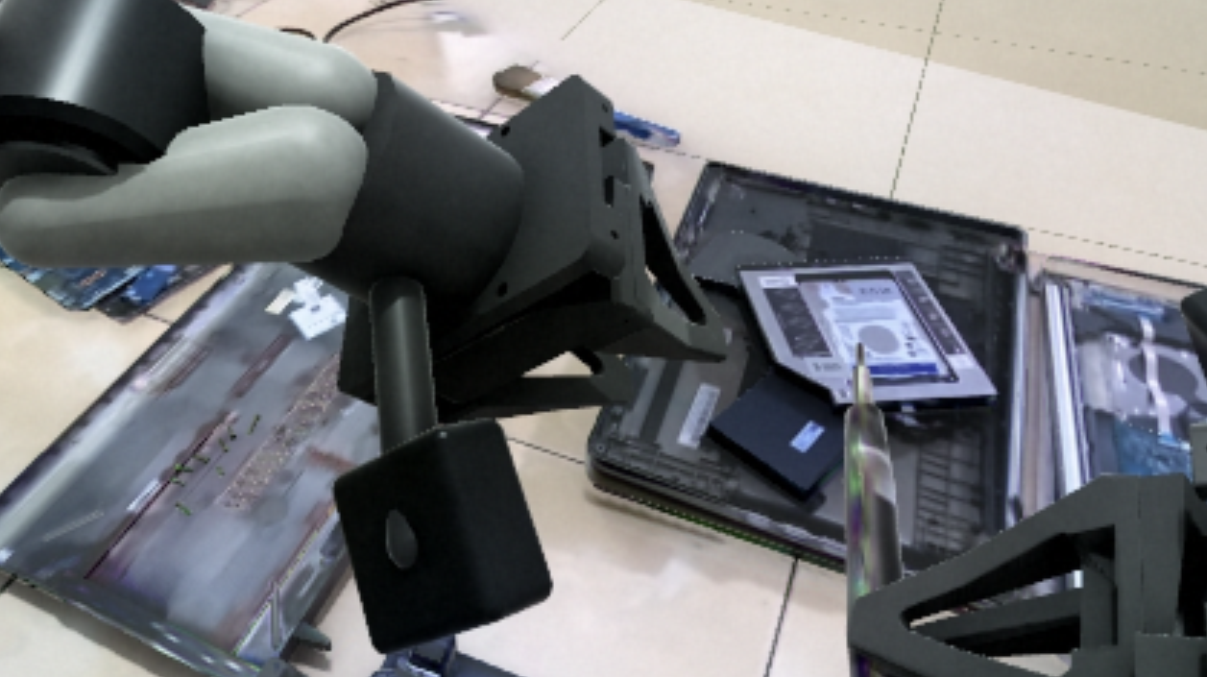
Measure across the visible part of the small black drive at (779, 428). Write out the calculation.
True size ~ 7.1 cm
Endpoints: (737, 399), (837, 469)
Size in the image = sqrt((837 - 737)**2 + (469 - 399)**2) = 122 px
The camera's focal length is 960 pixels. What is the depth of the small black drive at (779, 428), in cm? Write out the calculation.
Depth = focal length * true size / size in the image = 960 * 7.1 / 122 = 55.9 cm
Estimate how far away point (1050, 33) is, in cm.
114.2
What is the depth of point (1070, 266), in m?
0.732
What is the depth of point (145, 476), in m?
0.592
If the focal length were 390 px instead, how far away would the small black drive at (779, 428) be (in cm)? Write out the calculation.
Depth = focal length * true size / size in the image = 390 * 7.1 / 122 = 22.7 cm
